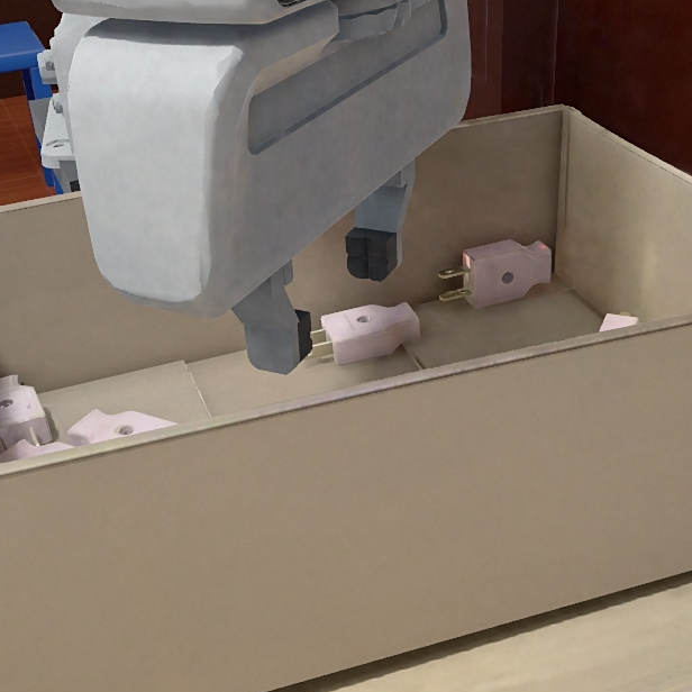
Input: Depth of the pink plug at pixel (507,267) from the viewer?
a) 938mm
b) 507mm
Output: b)
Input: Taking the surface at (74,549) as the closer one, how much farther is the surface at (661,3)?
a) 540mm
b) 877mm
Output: a)
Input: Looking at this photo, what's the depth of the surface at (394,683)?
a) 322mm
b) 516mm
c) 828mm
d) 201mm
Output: a)
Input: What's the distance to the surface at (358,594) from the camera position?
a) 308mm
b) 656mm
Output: a)
